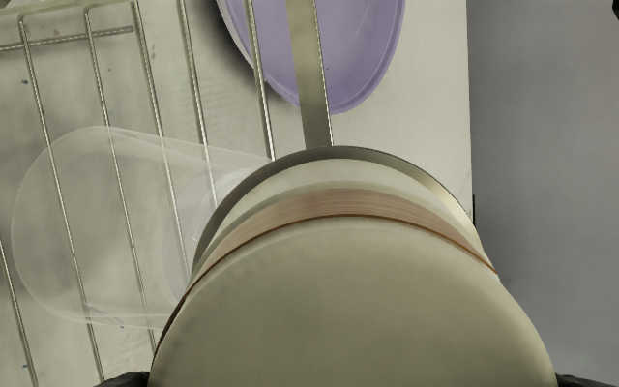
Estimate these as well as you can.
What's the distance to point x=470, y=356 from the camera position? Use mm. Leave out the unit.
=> 107
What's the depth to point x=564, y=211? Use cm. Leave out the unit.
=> 68.9
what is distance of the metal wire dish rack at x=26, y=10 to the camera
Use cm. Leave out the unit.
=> 22.3
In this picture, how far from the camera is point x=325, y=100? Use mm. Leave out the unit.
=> 280
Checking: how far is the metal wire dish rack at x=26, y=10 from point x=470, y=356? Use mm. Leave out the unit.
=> 182
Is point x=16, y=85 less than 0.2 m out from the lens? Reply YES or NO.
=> NO
